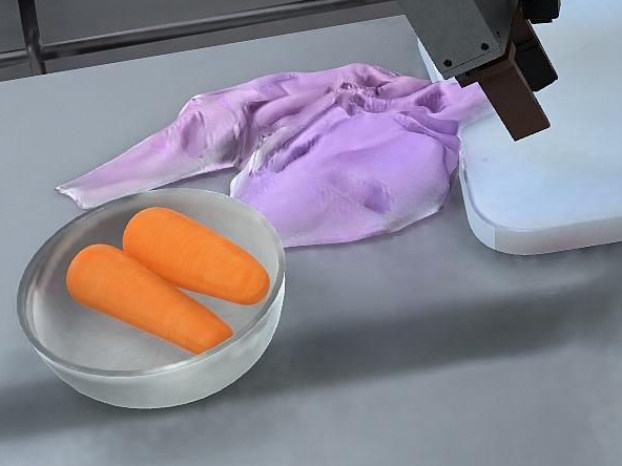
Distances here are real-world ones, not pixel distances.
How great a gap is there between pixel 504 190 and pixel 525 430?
0.23m

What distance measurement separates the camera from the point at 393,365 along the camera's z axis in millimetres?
1016

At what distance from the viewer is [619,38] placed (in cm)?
125.5

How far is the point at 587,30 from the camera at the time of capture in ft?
4.17

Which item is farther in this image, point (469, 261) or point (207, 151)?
point (207, 151)

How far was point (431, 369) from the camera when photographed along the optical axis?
100.9 centimetres

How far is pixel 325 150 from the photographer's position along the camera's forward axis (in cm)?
116.8

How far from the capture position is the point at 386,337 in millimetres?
1039

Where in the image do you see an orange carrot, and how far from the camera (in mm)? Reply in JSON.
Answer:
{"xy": [235, 273], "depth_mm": 977}

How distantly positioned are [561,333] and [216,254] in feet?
0.81

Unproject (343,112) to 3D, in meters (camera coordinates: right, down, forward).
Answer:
(0.026, -0.098, 1.190)

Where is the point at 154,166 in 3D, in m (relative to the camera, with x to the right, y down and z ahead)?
(-0.129, -0.055, 1.212)

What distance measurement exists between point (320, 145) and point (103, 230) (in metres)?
0.19

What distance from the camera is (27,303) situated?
1039 mm

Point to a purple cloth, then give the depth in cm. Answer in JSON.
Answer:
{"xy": [370, 132], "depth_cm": 116.4}

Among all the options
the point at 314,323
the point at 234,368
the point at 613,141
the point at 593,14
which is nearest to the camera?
the point at 234,368

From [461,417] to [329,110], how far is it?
12.94 inches

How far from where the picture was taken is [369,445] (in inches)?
37.87

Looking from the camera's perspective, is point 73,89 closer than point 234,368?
No
